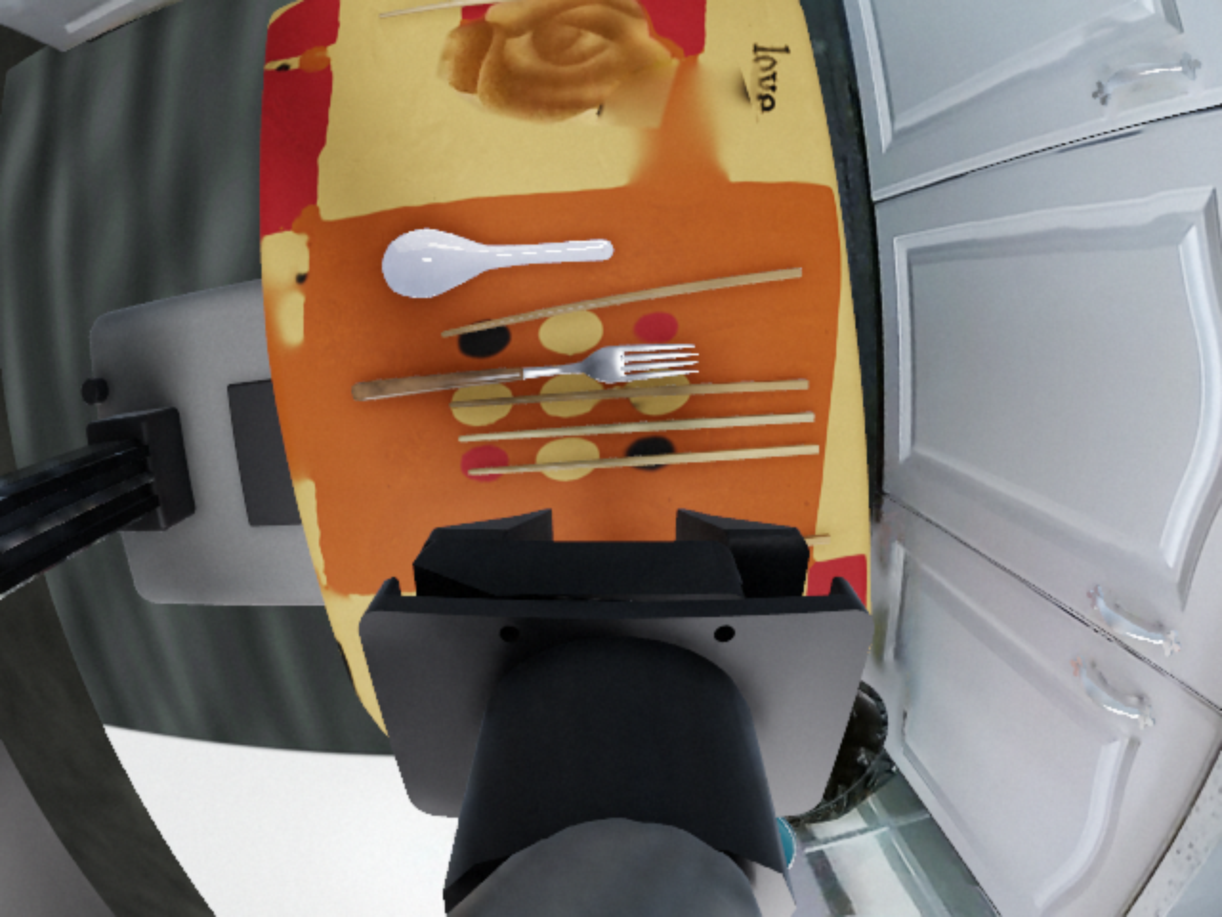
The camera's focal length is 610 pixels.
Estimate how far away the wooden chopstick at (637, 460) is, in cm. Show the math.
Real size ~ 23.2 cm
Edges: (468, 472), (818, 448)
Size in pixels = sqrt((818 - 468)**2 + (472 - 448)**2) = 351 px
Distance = focal length * real size / size in pixels = 610 * 23.2 / 351 = 40.3 cm
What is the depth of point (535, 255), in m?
0.356
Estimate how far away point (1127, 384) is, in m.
0.378
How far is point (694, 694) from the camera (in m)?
0.098
